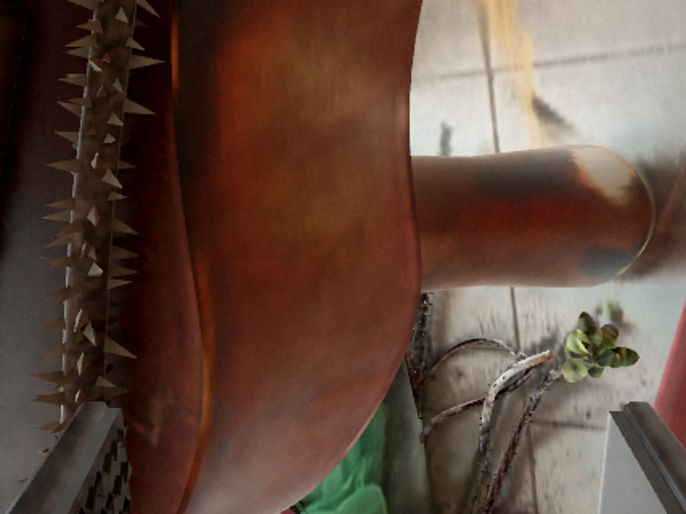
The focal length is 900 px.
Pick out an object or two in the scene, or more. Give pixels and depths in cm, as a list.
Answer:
- thorny stems (580, 347): 92.9 cm

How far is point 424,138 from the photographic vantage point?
3.684 ft

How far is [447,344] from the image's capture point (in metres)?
1.167

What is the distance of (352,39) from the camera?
330 mm

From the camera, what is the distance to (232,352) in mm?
290

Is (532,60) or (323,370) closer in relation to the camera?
(323,370)

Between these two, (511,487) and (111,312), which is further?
(511,487)

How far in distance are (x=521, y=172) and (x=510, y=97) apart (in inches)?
11.40

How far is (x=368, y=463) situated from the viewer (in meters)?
1.096

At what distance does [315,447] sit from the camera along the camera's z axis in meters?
0.407

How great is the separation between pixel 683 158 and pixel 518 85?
203 mm

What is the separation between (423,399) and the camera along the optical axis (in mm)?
1207

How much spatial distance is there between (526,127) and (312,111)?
769 mm

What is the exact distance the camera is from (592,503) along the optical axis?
109.9cm

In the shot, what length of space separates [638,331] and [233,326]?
0.825 m

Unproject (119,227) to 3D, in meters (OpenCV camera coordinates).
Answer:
(-0.069, -0.009, 0.278)

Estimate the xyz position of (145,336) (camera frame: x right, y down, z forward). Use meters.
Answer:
(-0.064, 0.026, 0.292)

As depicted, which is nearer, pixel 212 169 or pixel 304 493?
pixel 212 169
